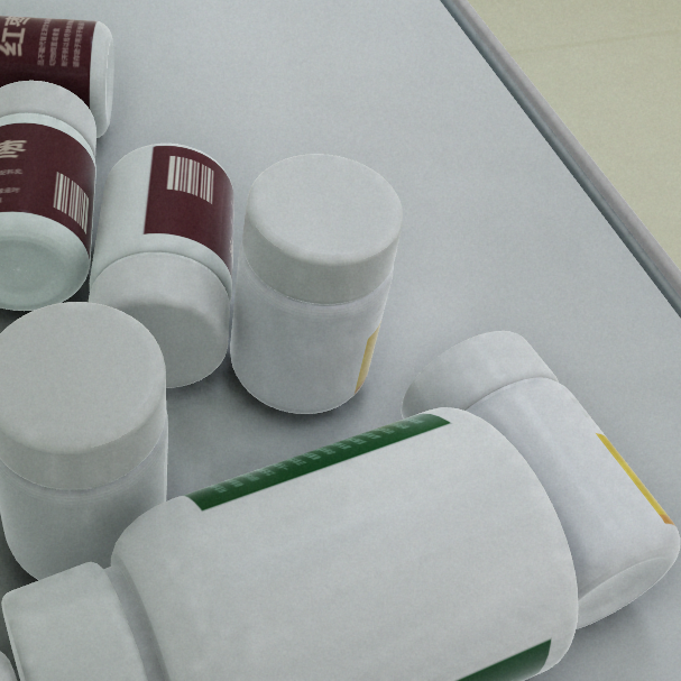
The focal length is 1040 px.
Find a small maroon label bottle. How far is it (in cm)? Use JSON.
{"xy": [37, 219], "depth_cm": 23.4}
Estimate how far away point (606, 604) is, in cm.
20.1
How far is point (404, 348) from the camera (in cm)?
25.4
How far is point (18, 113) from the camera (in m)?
0.258
